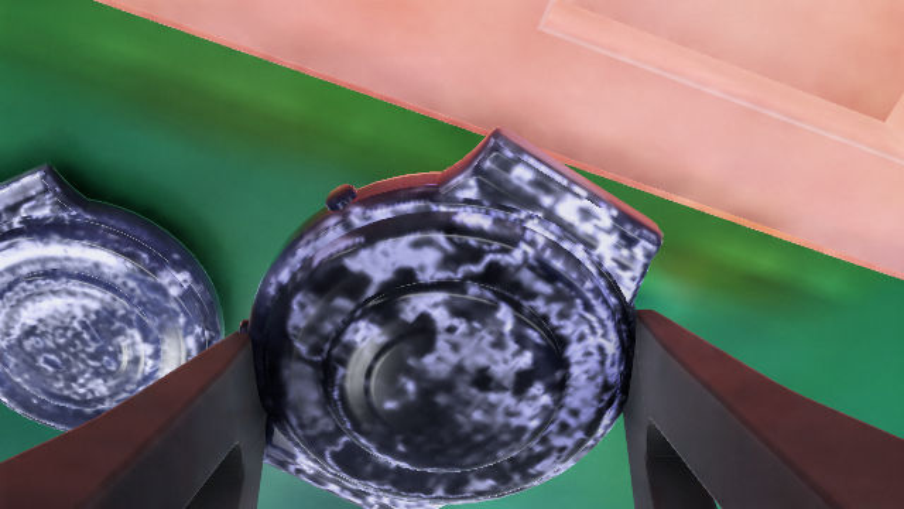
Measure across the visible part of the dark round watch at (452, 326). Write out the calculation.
True size ~ 4.6 cm
Edge pixels: (279, 247), (625, 406)
Size in pixels = sqrt((625 - 279)**2 + (406 - 247)**2) = 381 px
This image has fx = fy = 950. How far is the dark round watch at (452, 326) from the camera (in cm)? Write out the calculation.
Distance = focal length * true size / size in pixels = 950 * 4.6 / 381 = 11.5 cm
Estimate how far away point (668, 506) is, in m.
0.103
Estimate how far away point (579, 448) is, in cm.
11.9
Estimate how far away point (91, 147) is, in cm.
15.7
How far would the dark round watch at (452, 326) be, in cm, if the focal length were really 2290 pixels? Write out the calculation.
Distance = focal length * true size / size in pixels = 2290 * 4.6 / 381 = 27.6 cm
